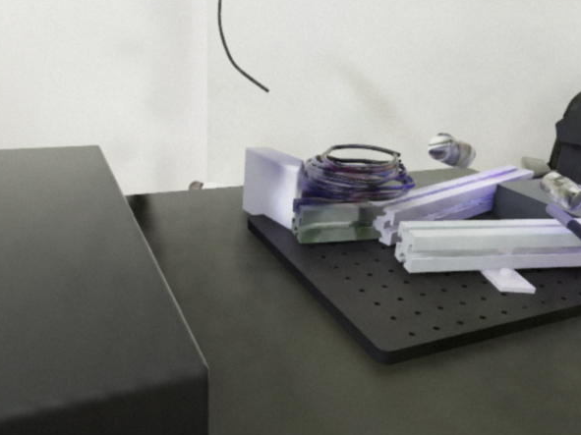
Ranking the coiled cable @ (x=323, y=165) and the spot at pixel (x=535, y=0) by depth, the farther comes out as the spot at pixel (x=535, y=0).
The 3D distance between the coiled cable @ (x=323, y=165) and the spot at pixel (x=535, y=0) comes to 95 centimetres.
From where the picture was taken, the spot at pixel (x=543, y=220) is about 57 centimetres away.
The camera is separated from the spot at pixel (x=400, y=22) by 128 centimetres.
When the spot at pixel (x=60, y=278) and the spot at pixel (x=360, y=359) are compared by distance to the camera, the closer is the spot at pixel (x=60, y=278).
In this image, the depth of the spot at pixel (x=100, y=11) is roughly 135 centimetres.
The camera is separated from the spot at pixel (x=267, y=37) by 133 centimetres.
